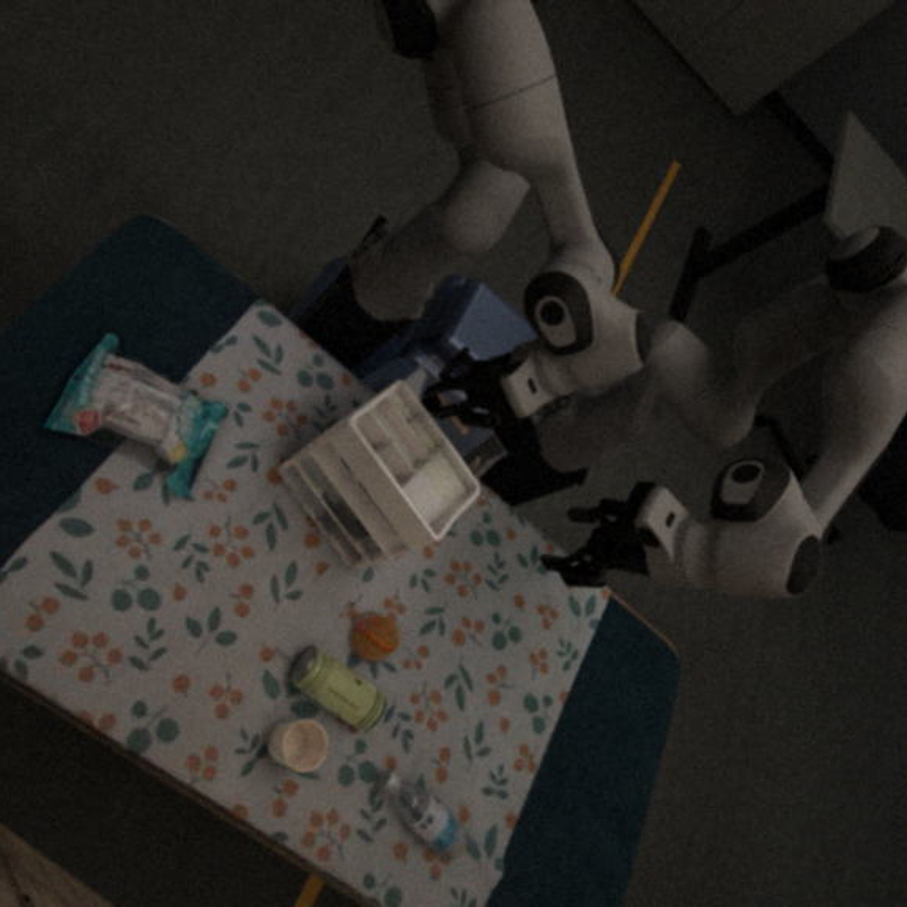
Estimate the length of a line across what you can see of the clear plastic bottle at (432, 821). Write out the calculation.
Physical span ~ 14.1 cm
Opposite edges: (398, 791), (464, 850)
Span in the image = sqrt((464 - 398)**2 + (850 - 791)**2) = 89 px
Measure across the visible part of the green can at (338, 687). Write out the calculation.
Physical span ~ 15.4 cm
Opposite edges: (296, 659), (381, 717)
Span in the image = sqrt((381 - 296)**2 + (717 - 659)**2) = 103 px
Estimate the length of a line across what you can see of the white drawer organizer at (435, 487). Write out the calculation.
Physical span ~ 21.9 cm
Opposite edges: (354, 409), (444, 533)
Span in the image = sqrt((444 - 354)**2 + (533 - 409)**2) = 153 px
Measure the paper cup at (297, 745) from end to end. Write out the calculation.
Physical span ~ 8.8 cm
Opposite edges: (268, 745), (327, 745)
Span in the image = 327 - 268 = 59 px
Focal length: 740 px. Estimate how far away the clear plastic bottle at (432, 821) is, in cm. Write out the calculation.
Distance = focal length * physical span / span in the image = 740 * 14.1 / 89 = 117.2 cm
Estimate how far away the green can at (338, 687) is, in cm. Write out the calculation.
Distance = focal length * physical span / span in the image = 740 * 15.4 / 103 = 110.6 cm
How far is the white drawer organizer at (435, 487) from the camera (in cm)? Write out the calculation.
Distance = focal length * physical span / span in the image = 740 * 21.9 / 153 = 105.9 cm
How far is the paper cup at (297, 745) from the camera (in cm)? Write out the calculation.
Distance = focal length * physical span / span in the image = 740 * 8.8 / 59 = 110.4 cm
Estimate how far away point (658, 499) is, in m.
0.919
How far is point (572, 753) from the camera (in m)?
1.372
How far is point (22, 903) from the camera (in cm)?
81.3
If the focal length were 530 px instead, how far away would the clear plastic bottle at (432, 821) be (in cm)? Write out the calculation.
Distance = focal length * physical span / span in the image = 530 * 14.1 / 89 = 84.0 cm
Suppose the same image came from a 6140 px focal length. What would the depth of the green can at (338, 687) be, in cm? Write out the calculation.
Distance = focal length * physical span / span in the image = 6140 * 15.4 / 103 = 918.0 cm
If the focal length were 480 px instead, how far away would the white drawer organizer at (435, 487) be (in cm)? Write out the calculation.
Distance = focal length * physical span / span in the image = 480 * 21.9 / 153 = 68.7 cm
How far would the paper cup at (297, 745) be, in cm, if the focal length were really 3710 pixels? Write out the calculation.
Distance = focal length * physical span / span in the image = 3710 * 8.8 / 59 = 553.4 cm
